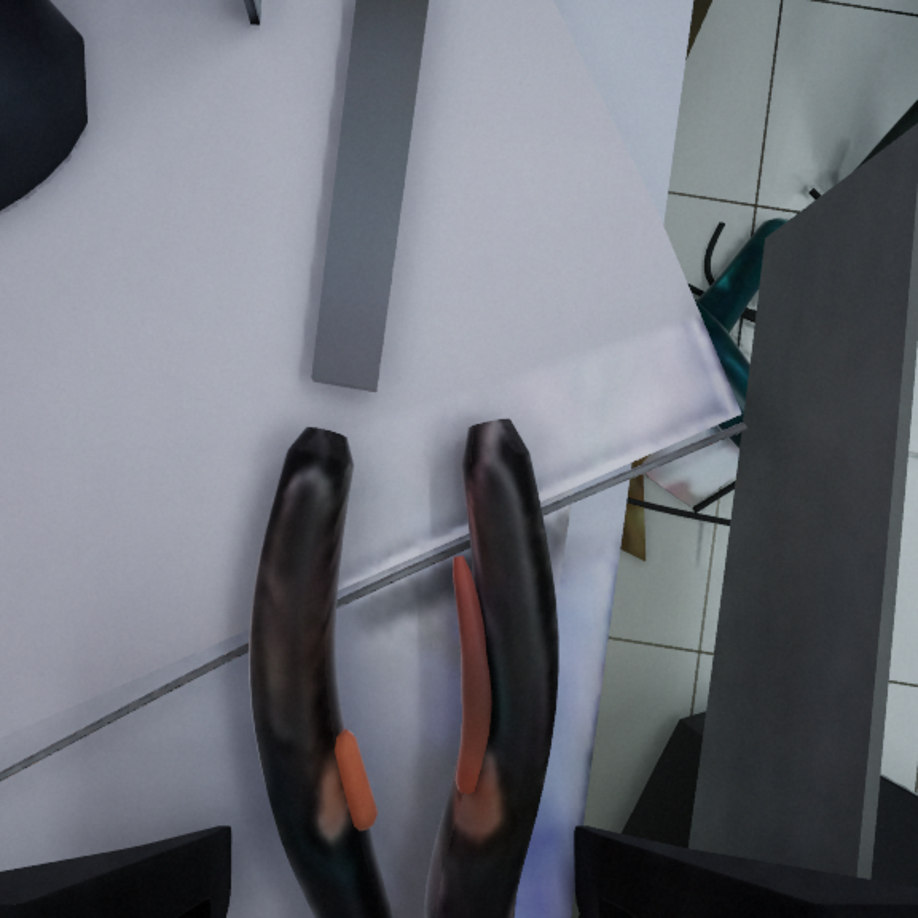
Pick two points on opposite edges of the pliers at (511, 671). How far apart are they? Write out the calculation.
Real span ~ 1.7 cm
Endpoints: (460, 667), (557, 676)
Span in pixels = sqrt((557 - 460)**2 + (676 - 667)**2) = 97 px
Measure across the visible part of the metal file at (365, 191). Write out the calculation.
Real span ~ 1.4 cm
Endpoints: (333, 187), (403, 196)
Span in pixels = sqrt((403 - 333)**2 + (196 - 187)**2) = 71 px
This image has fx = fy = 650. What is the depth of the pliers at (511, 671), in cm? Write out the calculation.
Depth = focal length * real span / span in pixels = 650 * 1.7 / 97 = 11.4 cm
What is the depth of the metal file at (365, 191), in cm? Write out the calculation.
Depth = focal length * real span / span in pixels = 650 * 1.4 / 71 = 12.8 cm
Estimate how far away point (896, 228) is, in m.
0.107
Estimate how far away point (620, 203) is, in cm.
13.6
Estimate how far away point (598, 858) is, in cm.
11.3
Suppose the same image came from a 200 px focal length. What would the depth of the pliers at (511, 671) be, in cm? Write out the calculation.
Depth = focal length * real span / span in pixels = 200 * 1.7 / 97 = 3.5 cm
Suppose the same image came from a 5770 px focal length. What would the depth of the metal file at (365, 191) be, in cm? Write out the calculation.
Depth = focal length * real span / span in pixels = 5770 * 1.4 / 71 = 113.8 cm
